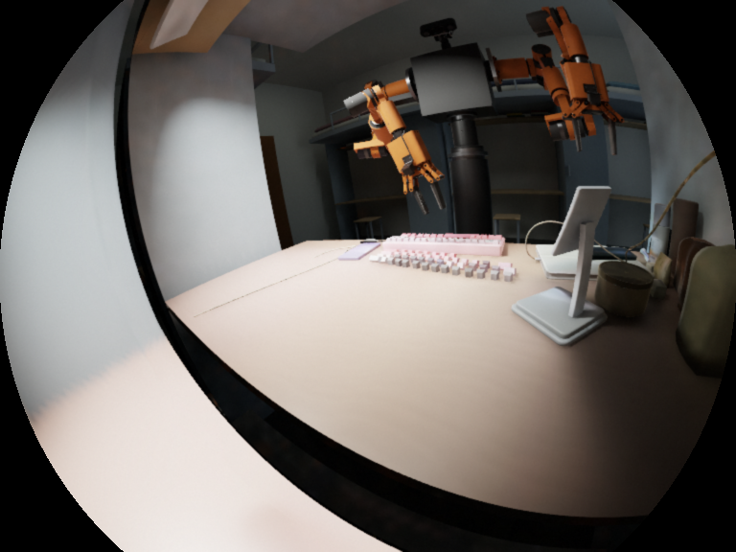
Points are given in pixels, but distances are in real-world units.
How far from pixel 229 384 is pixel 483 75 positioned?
1.550 metres

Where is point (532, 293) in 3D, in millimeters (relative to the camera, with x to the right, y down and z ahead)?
(297, 32, 393)

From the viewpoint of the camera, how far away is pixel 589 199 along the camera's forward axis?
0.212 m

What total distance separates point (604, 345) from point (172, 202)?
3.724 feet

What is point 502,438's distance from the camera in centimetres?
17.0

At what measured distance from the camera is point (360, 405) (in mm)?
244

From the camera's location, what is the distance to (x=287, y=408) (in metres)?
0.248

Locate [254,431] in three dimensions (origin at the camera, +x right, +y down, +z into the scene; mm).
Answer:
(-472, 648, 846)

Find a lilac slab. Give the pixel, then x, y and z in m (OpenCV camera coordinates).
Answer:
(363, 249), at (-0.014, -0.085, 0.818)

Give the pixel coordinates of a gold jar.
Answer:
(608, 295)

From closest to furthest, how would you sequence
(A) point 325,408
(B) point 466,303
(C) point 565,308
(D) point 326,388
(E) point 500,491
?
(E) point 500,491 < (A) point 325,408 < (D) point 326,388 < (C) point 565,308 < (B) point 466,303

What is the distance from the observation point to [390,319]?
40.4 centimetres

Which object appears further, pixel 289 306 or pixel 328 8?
pixel 328 8

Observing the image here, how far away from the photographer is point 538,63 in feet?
1.708

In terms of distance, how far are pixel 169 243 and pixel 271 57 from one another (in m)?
1.335

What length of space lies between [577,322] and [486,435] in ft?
0.704

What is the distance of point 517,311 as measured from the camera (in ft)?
1.119

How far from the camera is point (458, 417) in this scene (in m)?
0.206

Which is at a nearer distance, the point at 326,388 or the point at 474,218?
the point at 326,388
